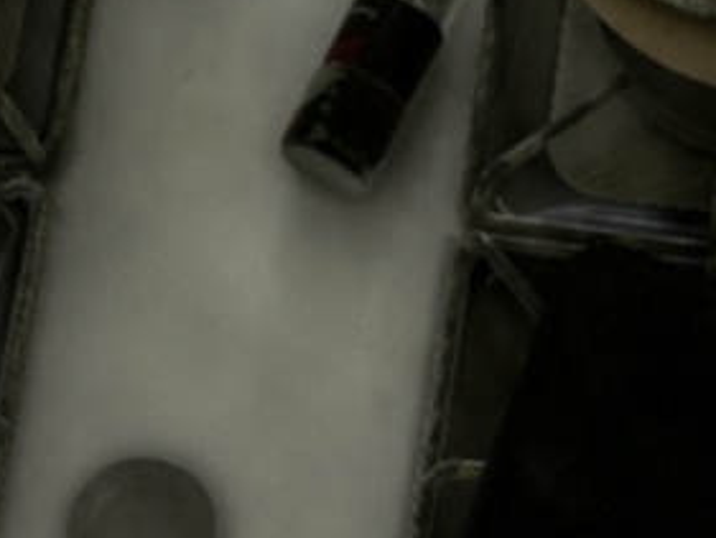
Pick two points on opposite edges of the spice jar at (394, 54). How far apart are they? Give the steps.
True size ≈ 4.1 cm
Opposite edges: (339, 26), (427, 71)
Apparent size = √((427 - 339)² + (71 - 26)²) = 99 px
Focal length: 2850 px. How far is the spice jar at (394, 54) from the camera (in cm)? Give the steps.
Distance = focal length × true size / apparent size = 2850 × 4.1 / 99 = 118.0 cm
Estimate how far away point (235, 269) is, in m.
1.198
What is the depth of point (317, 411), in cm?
117.9
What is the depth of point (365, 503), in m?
1.167
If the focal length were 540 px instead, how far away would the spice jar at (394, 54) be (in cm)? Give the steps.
Distance = focal length × true size / apparent size = 540 × 4.1 / 99 = 22.4 cm
